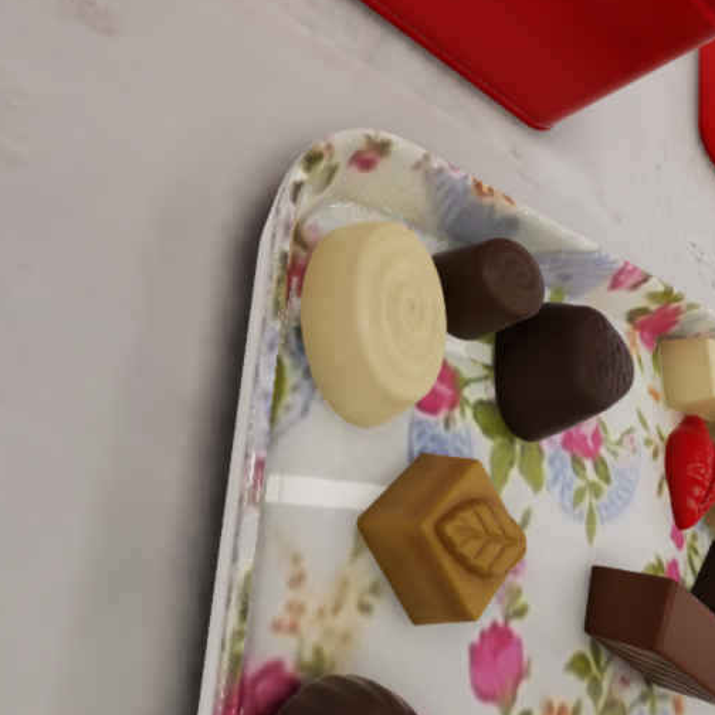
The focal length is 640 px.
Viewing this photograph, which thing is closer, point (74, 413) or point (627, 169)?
point (74, 413)

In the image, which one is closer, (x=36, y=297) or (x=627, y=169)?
(x=36, y=297)

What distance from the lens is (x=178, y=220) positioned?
0.350 ft

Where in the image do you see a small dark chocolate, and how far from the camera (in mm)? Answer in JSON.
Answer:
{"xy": [491, 301], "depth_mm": 123}

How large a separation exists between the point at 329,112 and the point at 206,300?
0.05m

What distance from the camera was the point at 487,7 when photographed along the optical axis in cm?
14.1

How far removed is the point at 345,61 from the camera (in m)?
0.14

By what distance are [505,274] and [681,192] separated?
6.26 inches

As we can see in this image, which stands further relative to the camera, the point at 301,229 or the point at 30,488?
the point at 301,229

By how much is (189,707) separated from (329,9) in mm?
135

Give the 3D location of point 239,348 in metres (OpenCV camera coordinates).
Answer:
(-0.020, -0.002, 0.110)

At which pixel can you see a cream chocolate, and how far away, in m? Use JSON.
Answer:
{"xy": [378, 291], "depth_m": 0.107}

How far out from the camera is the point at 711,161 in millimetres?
262

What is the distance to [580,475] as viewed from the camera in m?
0.15

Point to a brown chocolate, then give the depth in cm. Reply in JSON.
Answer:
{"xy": [653, 622], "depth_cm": 13.3}

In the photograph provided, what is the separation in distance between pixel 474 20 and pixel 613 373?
0.09m

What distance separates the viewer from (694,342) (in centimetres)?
18.5

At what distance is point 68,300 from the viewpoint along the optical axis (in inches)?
3.70

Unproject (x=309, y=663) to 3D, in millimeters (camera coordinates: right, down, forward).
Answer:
(-7, 47, 102)

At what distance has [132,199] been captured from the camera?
0.10 metres
